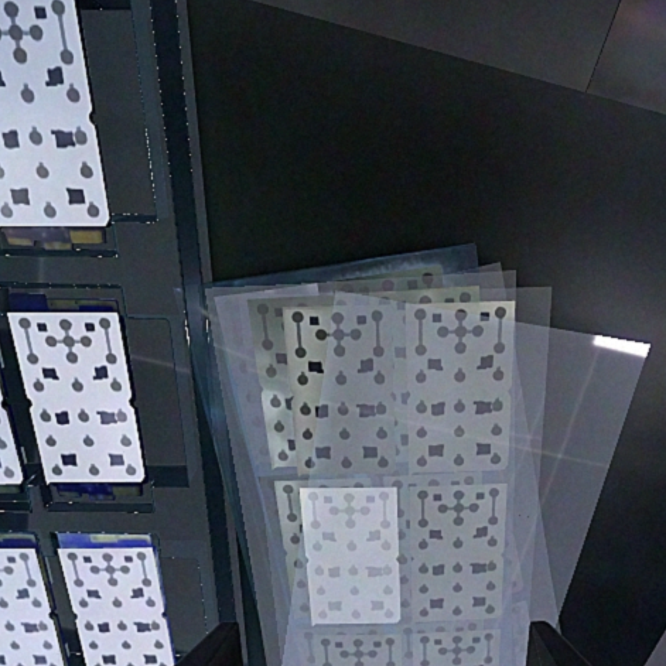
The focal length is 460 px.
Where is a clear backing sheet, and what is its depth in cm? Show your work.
Pixel: (388, 557)
Edge pixels: (304, 516), (579, 556)
Size in pixels = √((579 - 304)² + (556 - 516)²) = 278 px
True size ≈ 12.6 cm
Distance from the camera = focal length × true size / size in pixels = 460 × 12.6 / 278 = 20.8 cm
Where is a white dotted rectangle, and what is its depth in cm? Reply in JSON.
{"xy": [50, 149], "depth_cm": 16.7}
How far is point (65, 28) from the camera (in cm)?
15.7
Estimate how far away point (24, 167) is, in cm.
16.9
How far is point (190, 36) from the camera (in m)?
0.170
